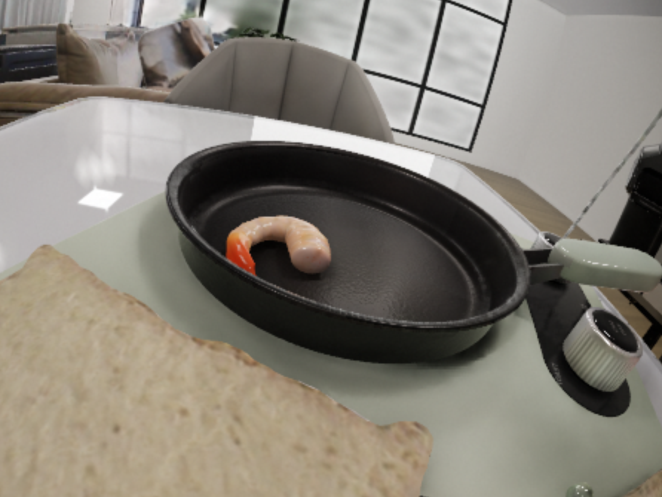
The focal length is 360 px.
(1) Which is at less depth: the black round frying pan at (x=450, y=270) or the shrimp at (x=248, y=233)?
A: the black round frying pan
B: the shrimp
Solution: B
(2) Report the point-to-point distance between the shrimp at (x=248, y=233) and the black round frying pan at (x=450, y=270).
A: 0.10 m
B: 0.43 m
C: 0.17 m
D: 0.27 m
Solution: A
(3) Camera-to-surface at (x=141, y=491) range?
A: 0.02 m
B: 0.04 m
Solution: B
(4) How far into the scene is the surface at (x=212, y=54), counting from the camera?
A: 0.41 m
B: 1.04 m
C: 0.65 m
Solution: C
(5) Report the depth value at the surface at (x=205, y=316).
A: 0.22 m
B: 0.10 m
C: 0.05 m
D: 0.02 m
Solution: B
